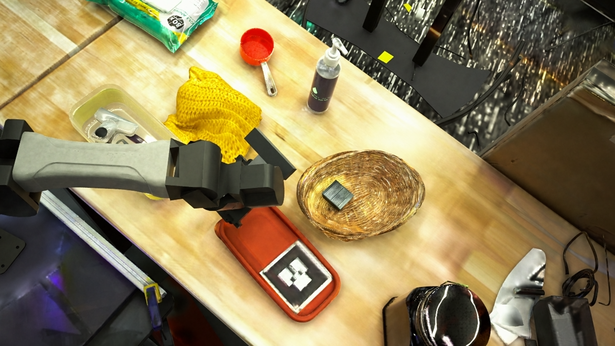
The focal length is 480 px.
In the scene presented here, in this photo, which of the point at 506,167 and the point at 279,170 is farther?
the point at 506,167

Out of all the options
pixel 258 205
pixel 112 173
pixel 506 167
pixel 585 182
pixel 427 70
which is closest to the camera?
pixel 112 173

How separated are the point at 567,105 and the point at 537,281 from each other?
1.231ft

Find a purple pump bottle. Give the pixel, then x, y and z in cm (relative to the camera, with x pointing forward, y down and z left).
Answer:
[319, 105], at (98.7, -13.9, -2.5)

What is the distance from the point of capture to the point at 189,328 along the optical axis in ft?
5.64

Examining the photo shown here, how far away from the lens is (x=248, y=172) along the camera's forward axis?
65.8 centimetres

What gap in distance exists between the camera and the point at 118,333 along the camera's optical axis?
0.89m

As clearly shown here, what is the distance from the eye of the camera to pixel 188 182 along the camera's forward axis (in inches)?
23.80

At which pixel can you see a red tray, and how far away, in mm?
(279, 268), 857 mm

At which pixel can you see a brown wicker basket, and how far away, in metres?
[316,198], 0.904 metres

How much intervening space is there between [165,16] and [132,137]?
279mm

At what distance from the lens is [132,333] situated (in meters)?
0.90

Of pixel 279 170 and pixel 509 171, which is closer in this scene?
pixel 279 170

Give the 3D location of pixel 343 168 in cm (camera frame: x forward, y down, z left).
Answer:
(92.4, -0.9, -6.9)

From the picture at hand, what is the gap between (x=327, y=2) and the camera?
2116mm

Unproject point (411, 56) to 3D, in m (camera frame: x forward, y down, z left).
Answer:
(2.070, -0.501, -0.449)

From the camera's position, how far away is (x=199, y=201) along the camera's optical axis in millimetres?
631

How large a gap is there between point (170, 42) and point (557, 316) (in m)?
0.91

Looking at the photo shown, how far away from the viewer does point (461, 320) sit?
70.4 cm

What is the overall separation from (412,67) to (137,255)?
1.35 meters
